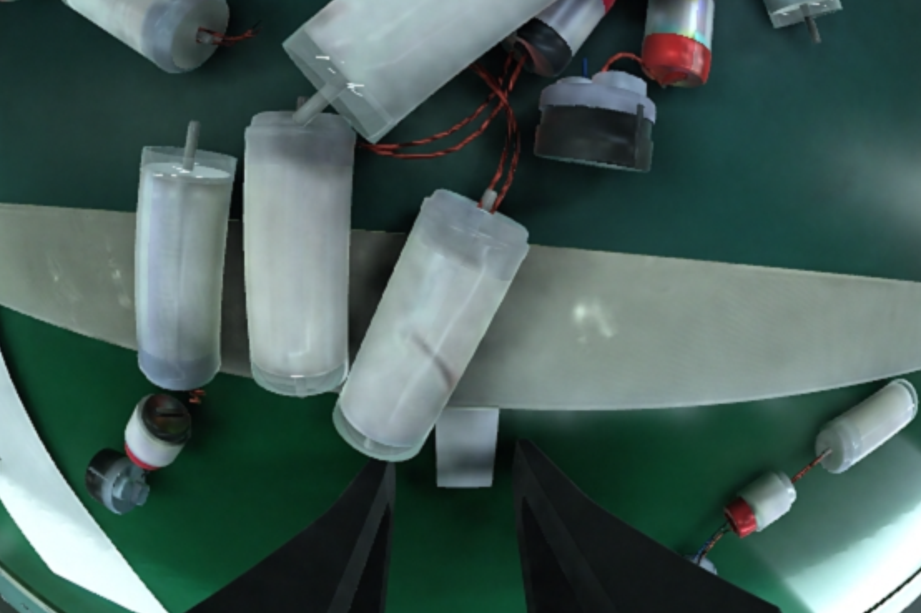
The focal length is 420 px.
From the hand camera, give the surface at (34, 284)'s vertical offset from the gripper centerline.
1. 4 cm up 2. 4 cm down
Answer: 1. 4 cm up
What forward advance puts the fingertips level with the surface at (34, 284)? A rough figure will do.
Answer: 1 cm
Which way should you move, and how far in each direction, so you point directly at the surface at (674, 147)?
1. 5 cm right, 8 cm down 2. 5 cm right, 8 cm up 3. 5 cm left, 8 cm down 4. 5 cm left, 8 cm up
Answer: 2. 5 cm right, 8 cm up
What's the horizontal offset of the surface at (34, 284) from the tool tip in this view?
1. 14 cm right 2. 14 cm left
Answer: 2. 14 cm left
